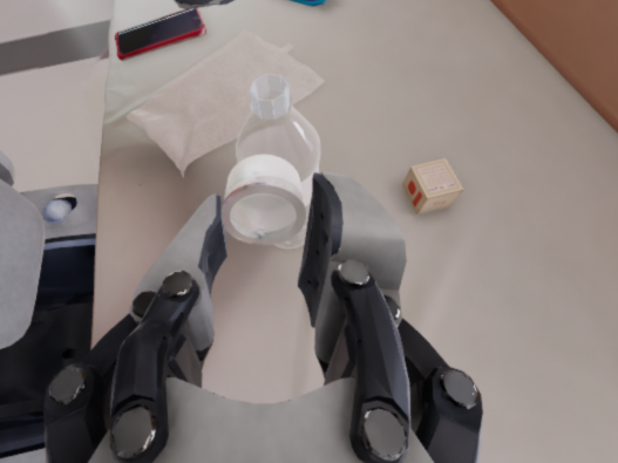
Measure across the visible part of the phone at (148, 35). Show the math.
Physical span ≈ 16.7 cm
Opposite edges: (116, 46), (202, 19)
Span in the image = √((202 - 116)² + (46 - 19)²) = 90 px
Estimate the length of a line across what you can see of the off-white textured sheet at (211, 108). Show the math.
Physical span ≈ 26.2 cm
Opposite edges: (159, 145), (288, 54)
Span in the image = √((288 - 159)² + (145 - 54)²) = 158 px
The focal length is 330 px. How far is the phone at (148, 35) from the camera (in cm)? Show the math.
Distance = focal length · physical span / span in the image = 330 · 16.7 / 90 = 61.2 cm
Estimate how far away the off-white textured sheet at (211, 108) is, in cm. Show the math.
Distance = focal length · physical span / span in the image = 330 · 26.2 / 158 = 54.7 cm
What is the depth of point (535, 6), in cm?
48.0
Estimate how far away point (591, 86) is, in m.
0.432
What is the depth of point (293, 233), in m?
0.129
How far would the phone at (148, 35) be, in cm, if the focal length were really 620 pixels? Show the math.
Distance = focal length · physical span / span in the image = 620 · 16.7 / 90 = 115.0 cm
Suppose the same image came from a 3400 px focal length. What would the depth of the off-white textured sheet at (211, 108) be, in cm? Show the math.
Distance = focal length · physical span / span in the image = 3400 · 26.2 / 158 = 563.8 cm
